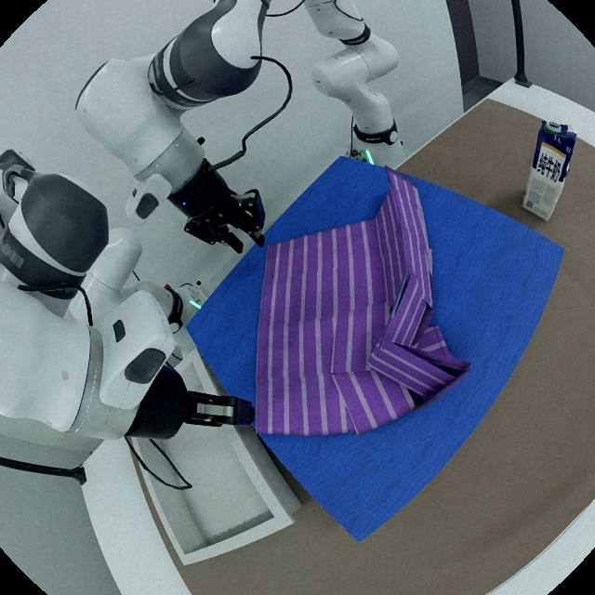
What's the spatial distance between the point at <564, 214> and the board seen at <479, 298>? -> I get 38.0 cm.
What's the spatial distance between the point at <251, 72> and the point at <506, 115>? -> I get 82.2 cm.
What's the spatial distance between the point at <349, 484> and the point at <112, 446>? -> I get 76.9 cm.
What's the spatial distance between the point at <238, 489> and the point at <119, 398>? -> I get 40.4 cm.
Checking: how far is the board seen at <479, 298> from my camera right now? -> 29.9 cm.
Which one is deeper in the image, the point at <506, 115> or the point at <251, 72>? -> That would be the point at <506, 115>.
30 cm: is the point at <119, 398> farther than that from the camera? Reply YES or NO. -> NO
